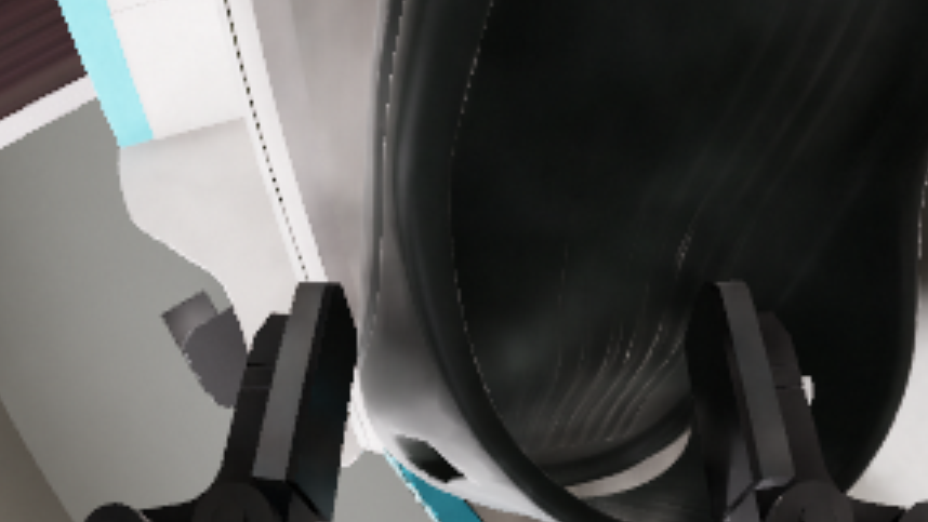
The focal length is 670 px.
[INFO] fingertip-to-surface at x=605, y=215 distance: 0.02 m
